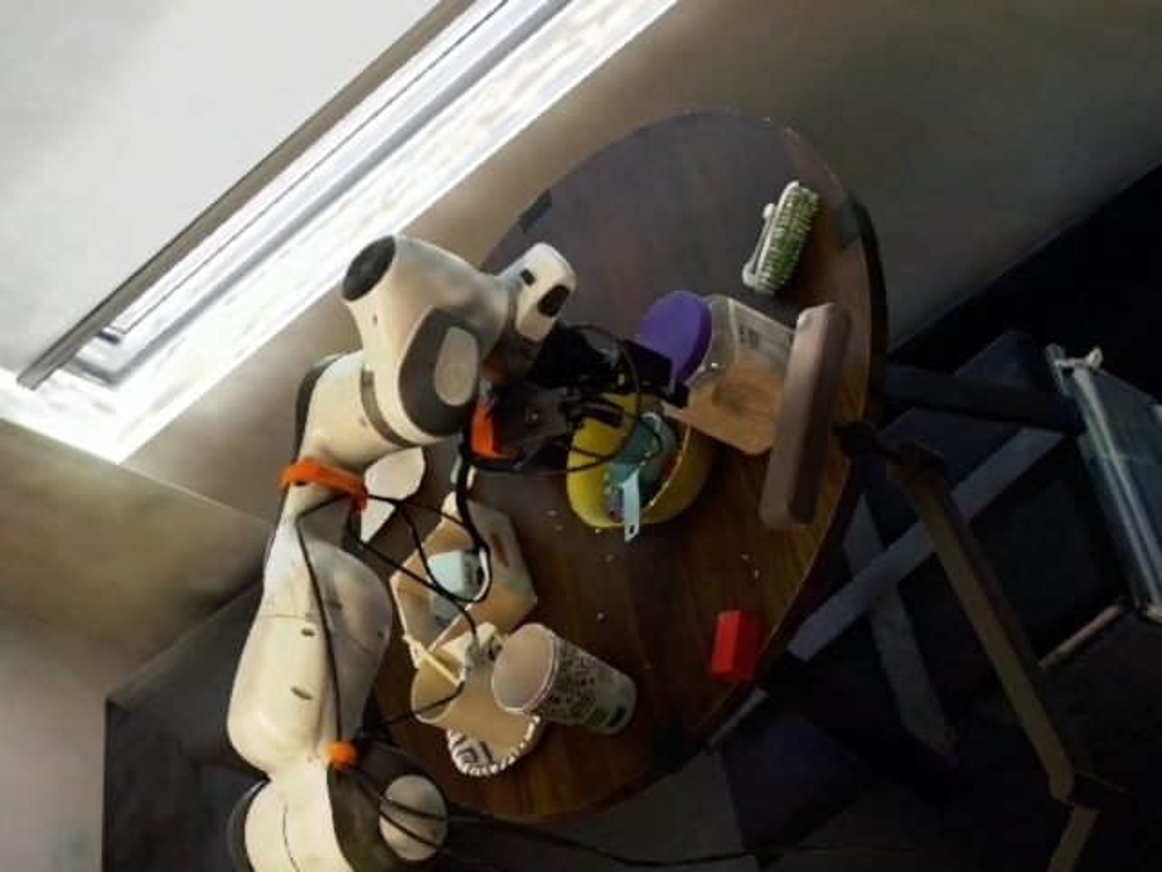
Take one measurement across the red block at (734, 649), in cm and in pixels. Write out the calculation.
Real size ~ 6.6 cm
Edge pixels: (730, 681), (741, 610)
Size in pixels = sqrt((741 - 730)**2 + (681 - 610)**2) = 72 px
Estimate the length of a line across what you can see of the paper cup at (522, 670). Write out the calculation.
Real size ~ 8.5 cm
Edge pixels: (504, 708), (544, 628)
Size in pixels = sqrt((544 - 504)**2 + (708 - 628)**2) = 89 px
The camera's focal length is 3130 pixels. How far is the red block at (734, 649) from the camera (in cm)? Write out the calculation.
Distance = focal length * real size / size in pixels = 3130 * 6.6 / 72 = 286.9 cm
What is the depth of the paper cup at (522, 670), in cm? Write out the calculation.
Distance = focal length * real size / size in pixels = 3130 * 8.5 / 89 = 298.9 cm
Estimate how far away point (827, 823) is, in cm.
346.1
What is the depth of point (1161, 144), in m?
4.049
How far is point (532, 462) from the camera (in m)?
3.214
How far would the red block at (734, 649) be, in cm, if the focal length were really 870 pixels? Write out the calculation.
Distance = focal length * real size / size in pixels = 870 * 6.6 / 72 = 79.8 cm
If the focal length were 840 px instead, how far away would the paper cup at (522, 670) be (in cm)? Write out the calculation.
Distance = focal length * real size / size in pixels = 840 * 8.5 / 89 = 80.2 cm
